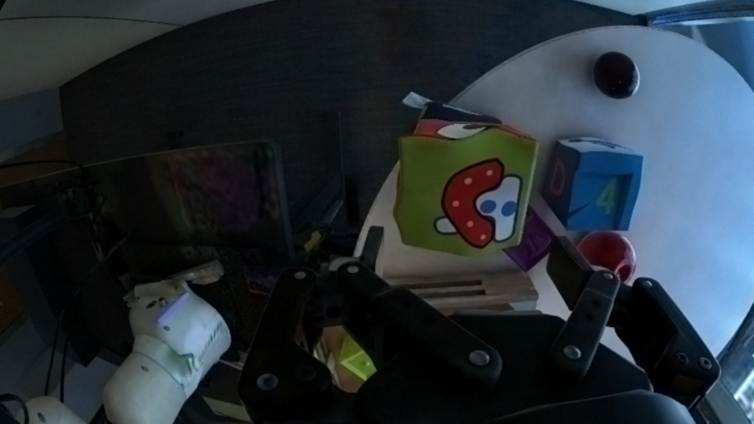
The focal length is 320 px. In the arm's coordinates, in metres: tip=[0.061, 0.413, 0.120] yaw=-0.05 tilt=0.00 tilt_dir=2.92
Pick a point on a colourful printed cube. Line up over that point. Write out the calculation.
Colourful printed cube: at (458, 171)
Where the gripper would land: (461, 214)
Offset right in the picture ≈ -0.004 m
Offset up in the picture ≈ 0.029 m
Picture right, in the arm's axes = (cos(yaw), sin(yaw)) = (cos(-0.05), sin(-0.05)) = (0.999, -0.050)
Picture up, in the arm's axes = (-sin(yaw), cos(yaw)) = (0.050, 0.999)
Move = offset right * picture right + offset up * picture up = -0.004 * (0.999, -0.050) + 0.029 * (0.050, 0.999) = (-0.003, 0.029) m
Target = tip + move = (0.061, 0.413) + (-0.003, 0.029) = (0.058, 0.442) m
Length of the move = sqrt((-0.003)^2 + 0.029^2) = 0.029 m
Already lined up (within 0.02 m)? 0.029 >= 0.02, so no
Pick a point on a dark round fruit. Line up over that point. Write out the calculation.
Dark round fruit: at (620, 77)
Where the gripper would land: (461, 214)
Offset right in the picture ≈ 0.171 m
Offset up in the picture ≈ 0.115 m
Picture right, in the arm's axes = (cos(yaw), sin(yaw)) = (cos(-0.05), sin(-0.05)) = (0.999, -0.050)
Picture up, in the arm's axes = (-sin(yaw), cos(yaw)) = (0.050, 0.999)
Move = offset right * picture right + offset up * picture up = 0.171 * (0.999, -0.050) + 0.115 * (0.050, 0.999) = (0.177, 0.106) m
Target = tip + move = (0.061, 0.413) + (0.177, 0.106) = (0.238, 0.519) m
Length of the move = sqrt(0.177^2 + 0.106^2) = 0.206 m
Already lined up (within 0.02 m)? 0.206 >= 0.02, so no
